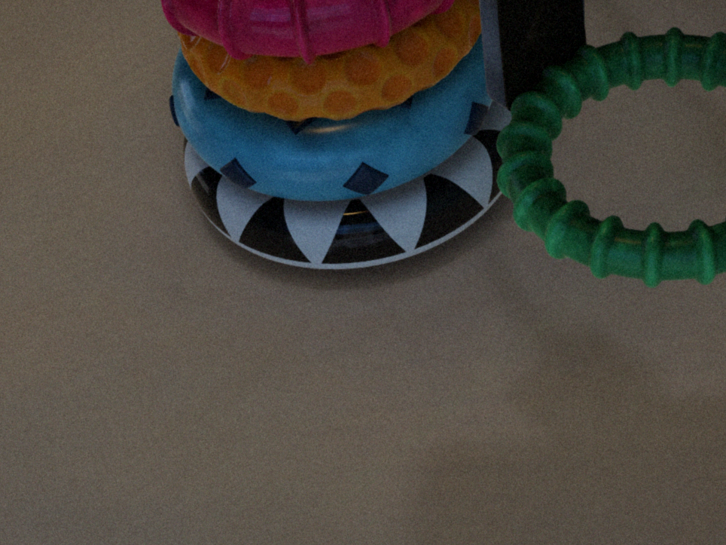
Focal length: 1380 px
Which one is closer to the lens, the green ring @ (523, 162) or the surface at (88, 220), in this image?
the green ring @ (523, 162)
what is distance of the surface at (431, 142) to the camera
14.8 in
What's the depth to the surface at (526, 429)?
14.2 in
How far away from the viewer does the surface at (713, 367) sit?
14.4 in
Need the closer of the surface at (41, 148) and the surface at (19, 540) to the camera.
the surface at (19, 540)
